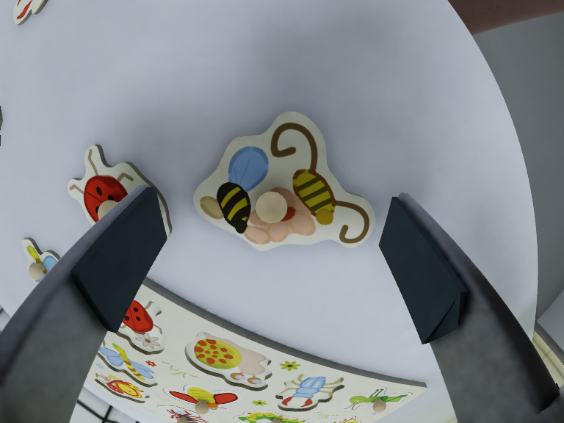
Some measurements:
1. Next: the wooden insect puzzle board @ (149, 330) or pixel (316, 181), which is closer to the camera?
pixel (316, 181)
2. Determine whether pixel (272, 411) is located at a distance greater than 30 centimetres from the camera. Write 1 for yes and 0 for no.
0
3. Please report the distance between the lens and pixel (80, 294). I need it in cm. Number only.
4.0
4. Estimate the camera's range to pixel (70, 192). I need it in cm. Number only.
10.0
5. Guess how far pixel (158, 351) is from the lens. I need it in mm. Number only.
141
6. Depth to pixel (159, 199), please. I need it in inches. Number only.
4.0
